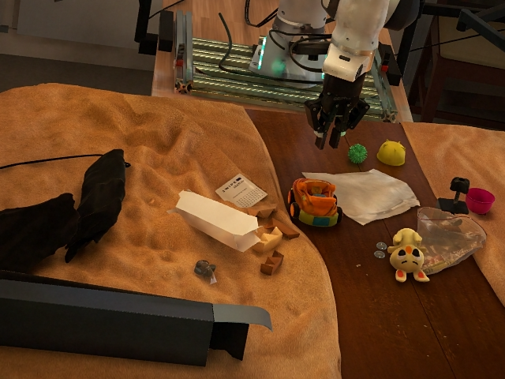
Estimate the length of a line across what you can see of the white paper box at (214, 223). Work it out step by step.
Physical size ≈ 6.0 cm
Endpoints: (208, 235), (224, 204)
Size in pixels = √((224 - 208)² + (235 - 204)²) = 35 px
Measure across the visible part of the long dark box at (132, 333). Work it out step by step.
Physical size ≈ 9.8 cm
Endpoints: (130, 359), (137, 294)
Size in pixels = √((137 - 130)² + (359 - 294)²) = 65 px
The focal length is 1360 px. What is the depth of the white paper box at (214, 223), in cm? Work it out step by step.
Depth = focal length · physical size / size in pixels = 1360 · 6.0 / 35 = 233.1 cm
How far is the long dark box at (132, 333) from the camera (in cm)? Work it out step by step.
Depth = focal length · physical size / size in pixels = 1360 · 9.8 / 65 = 205.0 cm
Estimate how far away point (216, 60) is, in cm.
314.5
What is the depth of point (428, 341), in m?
2.271
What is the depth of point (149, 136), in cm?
265.2
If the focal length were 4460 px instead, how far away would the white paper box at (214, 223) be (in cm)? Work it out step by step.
Depth = focal length · physical size / size in pixels = 4460 · 6.0 / 35 = 764.6 cm
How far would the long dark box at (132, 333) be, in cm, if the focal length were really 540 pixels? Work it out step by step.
Depth = focal length · physical size / size in pixels = 540 · 9.8 / 65 = 81.4 cm
